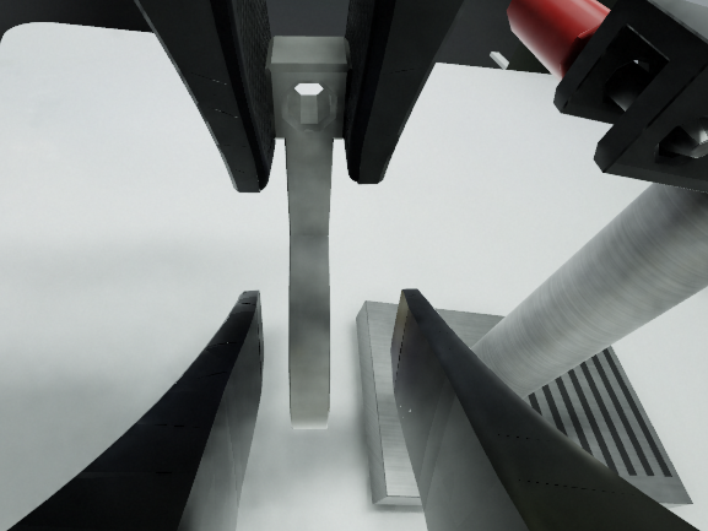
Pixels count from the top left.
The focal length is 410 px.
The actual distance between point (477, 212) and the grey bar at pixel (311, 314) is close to 24.1 centimetres.
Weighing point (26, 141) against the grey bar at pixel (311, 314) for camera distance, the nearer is the grey bar at pixel (311, 314).
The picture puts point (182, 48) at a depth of 4.9 centimetres.
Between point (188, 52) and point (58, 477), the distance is 15.7 centimetres.
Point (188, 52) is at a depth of 5.0 centimetres.
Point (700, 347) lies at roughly 28.0 centimetres from the camera.
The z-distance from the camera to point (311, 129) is 7.3 centimetres.
